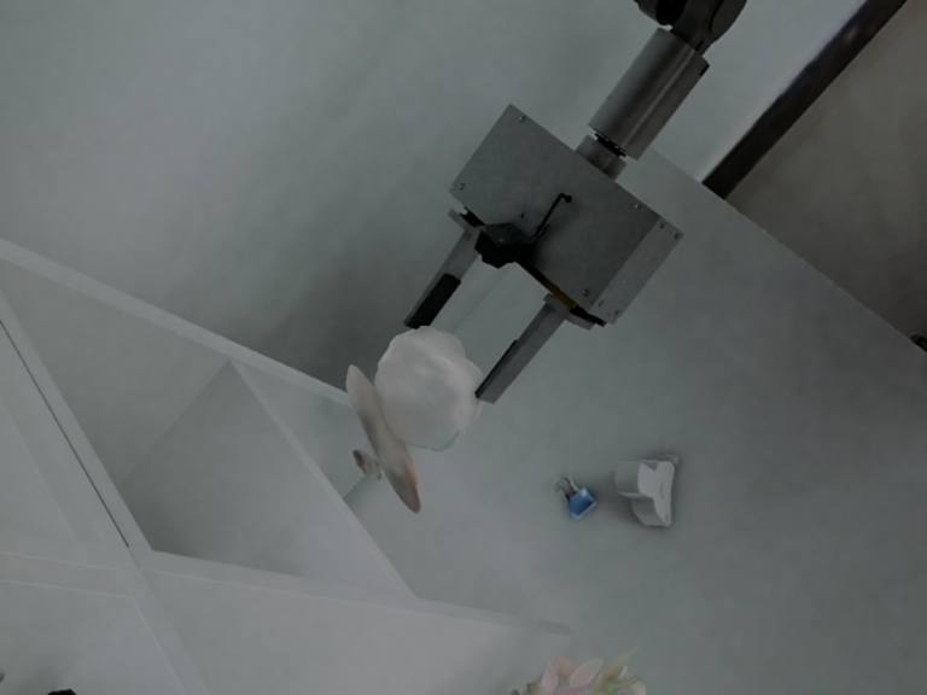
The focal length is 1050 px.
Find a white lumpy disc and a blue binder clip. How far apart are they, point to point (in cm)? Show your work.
White lumpy disc: pixel (417, 416), depth ≈ 80.5 cm
Blue binder clip: pixel (576, 512), depth ≈ 91.1 cm
Gap across the image ≈ 16.1 cm
Depth gap = 91.1 - 80.5 = 10.6 cm
Straight-line distance = sqrt(gap across the image^2 + depth gap^2) = sqrt(16.1^2 + 10.6^2) = 19.3 cm
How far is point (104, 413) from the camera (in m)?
0.78
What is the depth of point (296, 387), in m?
0.89
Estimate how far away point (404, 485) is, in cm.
79.1
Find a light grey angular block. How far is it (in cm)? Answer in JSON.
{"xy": [646, 477], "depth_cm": 82.8}
